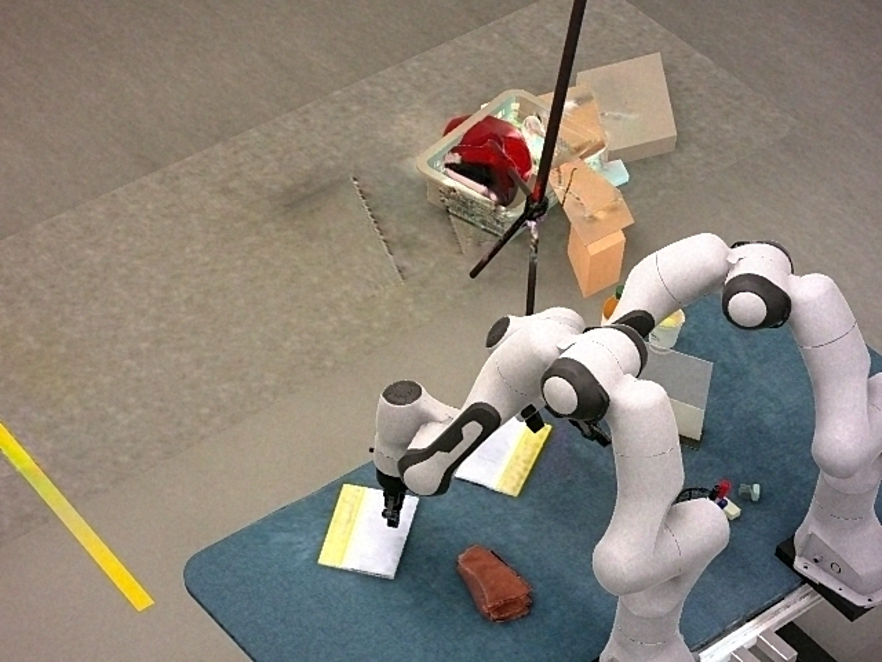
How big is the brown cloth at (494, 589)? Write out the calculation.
Physical span ~ 16.9 cm
Opposite edges: (458, 556), (522, 615)
Span in pixels = sqrt((522 - 458)**2 + (615 - 556)**2) = 87 px
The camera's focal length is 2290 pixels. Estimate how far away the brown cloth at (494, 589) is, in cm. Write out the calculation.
Depth = focal length * physical span / span in pixels = 2290 * 16.9 / 87 = 444.8 cm
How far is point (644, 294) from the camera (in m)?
4.07
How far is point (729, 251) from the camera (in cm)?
405.4
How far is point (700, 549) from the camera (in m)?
3.85
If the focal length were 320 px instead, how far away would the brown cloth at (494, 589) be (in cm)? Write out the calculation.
Depth = focal length * physical span / span in pixels = 320 * 16.9 / 87 = 62.2 cm
